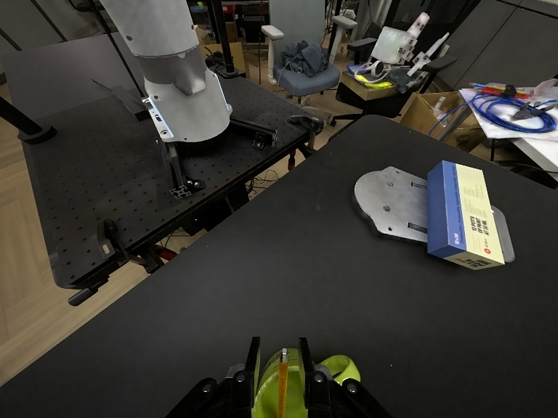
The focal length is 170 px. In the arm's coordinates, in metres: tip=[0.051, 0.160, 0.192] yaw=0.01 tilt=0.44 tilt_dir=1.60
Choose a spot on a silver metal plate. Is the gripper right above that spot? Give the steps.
Silver metal plate: pixel (389, 202)
Going straight down, the gripper lands at: (279, 331)
Error right in the picture ≈ 0.231 m
Error up in the picture ≈ 0.222 m
Picture right, in the arm's axes = (cos(yaw), sin(yaw)) = (cos(0.01), sin(0.01)) = (1.000, 0.010)
Picture up, in the arm's axes = (-sin(yaw), cos(yaw)) = (-0.010, 1.000)
Move = error right · picture right + error up · picture up = 0.231 · (1.000, 0.010) + 0.222 · (-0.010, 1.000) = (0.229, 0.224) m
Target = tip + move = (0.051, 0.160) + (0.229, 0.224) = (0.280, 0.384) m
Distance to move = √(0.229² + 0.224²) = 0.320 m
Lined up (within 0.02 m)? 0.320 ≥ 0.02, so no
